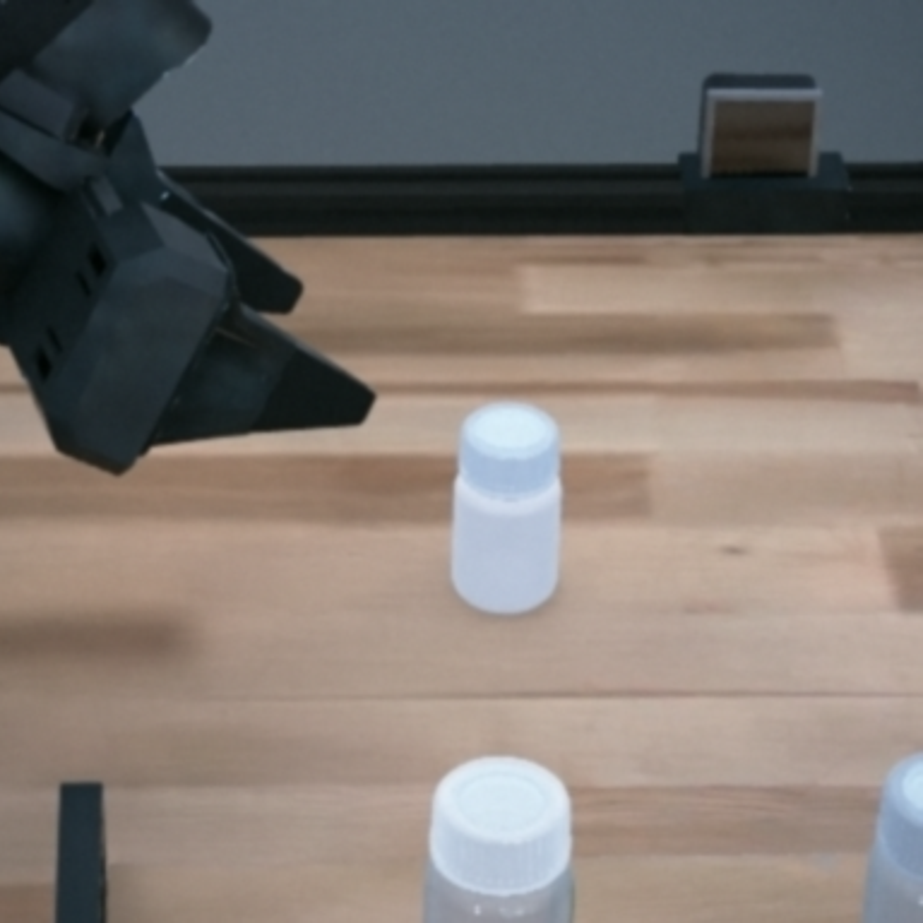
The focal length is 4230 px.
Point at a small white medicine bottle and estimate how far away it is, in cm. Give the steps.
Location: (517, 575)
Edge pixels: (452, 543), (557, 546)
Span in pixels = √((557 - 452)² + (546 - 543)²) = 105 px
Real span ≈ 3.3 cm
Distance from the camera = focal length · real span / span in pixels = 4230 · 3.3 / 105 = 132.9 cm
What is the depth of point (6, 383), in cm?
146.1
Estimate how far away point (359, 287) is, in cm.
151.2
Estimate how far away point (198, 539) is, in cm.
138.7
